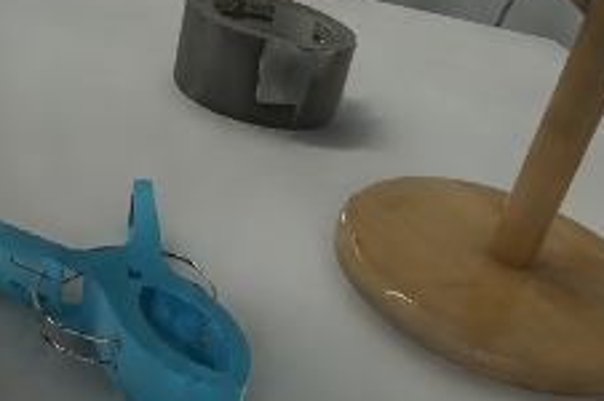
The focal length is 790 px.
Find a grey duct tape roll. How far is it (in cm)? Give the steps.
Position in the image: (308, 49)
Opposite edges: (179, 38), (347, 80)
Apparent size = √((347 - 179)² + (80 - 38)²) = 173 px
Real size ≈ 9.8 cm
Depth = focal length × real size / apparent size = 790 × 9.8 / 173 = 44.8 cm
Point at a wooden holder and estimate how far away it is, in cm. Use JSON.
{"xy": [517, 327], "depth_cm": 31.3}
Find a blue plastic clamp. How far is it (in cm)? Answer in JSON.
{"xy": [201, 394], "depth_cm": 22.5}
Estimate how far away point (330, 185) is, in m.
0.409
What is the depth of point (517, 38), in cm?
86.2
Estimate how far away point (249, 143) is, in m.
0.425
